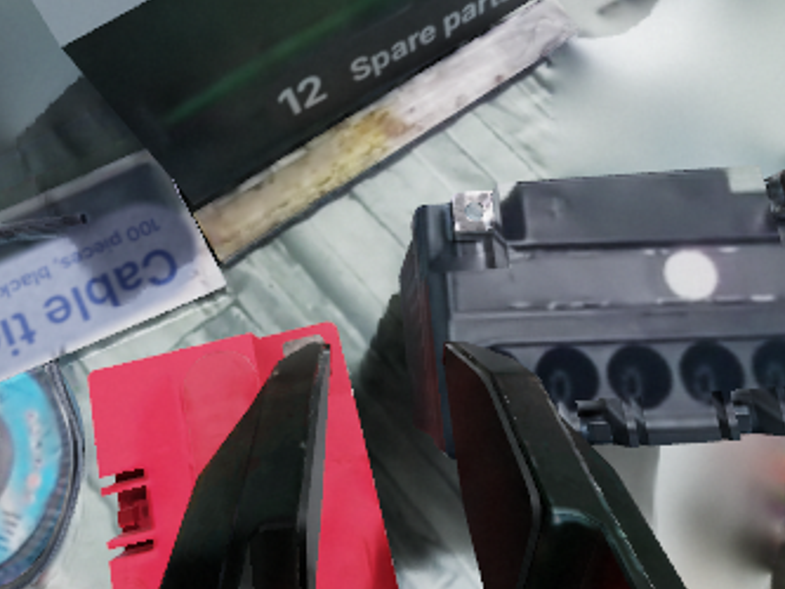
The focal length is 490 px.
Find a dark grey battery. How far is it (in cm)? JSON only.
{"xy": [597, 276], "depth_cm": 12.6}
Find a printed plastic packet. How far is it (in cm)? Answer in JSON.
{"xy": [48, 316], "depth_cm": 21.8}
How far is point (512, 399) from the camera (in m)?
0.071
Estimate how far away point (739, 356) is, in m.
0.121
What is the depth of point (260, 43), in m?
0.170
